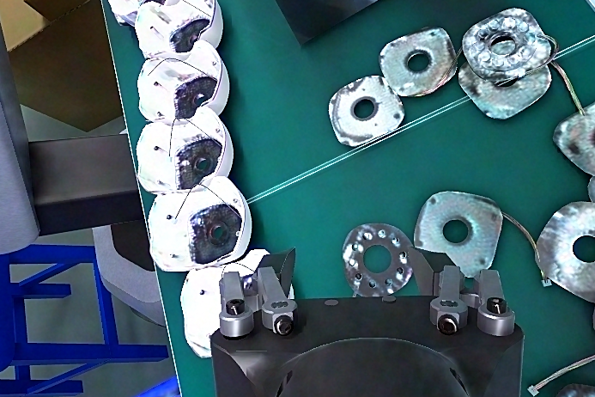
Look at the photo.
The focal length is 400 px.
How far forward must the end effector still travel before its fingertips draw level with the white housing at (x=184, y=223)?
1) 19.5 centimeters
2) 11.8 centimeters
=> 2
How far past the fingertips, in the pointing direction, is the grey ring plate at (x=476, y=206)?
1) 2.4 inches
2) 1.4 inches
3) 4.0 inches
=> 1
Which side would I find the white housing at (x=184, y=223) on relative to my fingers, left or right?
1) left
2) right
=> 1
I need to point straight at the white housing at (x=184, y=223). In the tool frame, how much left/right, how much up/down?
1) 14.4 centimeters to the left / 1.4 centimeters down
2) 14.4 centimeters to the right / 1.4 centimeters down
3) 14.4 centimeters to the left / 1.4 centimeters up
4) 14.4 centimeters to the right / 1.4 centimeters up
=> 1
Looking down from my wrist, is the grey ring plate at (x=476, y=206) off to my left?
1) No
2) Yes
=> 1
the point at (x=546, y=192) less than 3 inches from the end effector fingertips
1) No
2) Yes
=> 1
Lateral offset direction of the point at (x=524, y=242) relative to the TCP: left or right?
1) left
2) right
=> 2
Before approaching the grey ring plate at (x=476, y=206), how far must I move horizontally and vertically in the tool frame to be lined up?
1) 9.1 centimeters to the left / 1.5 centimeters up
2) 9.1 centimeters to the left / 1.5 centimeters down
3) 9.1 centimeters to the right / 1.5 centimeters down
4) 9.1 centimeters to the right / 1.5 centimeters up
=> 4
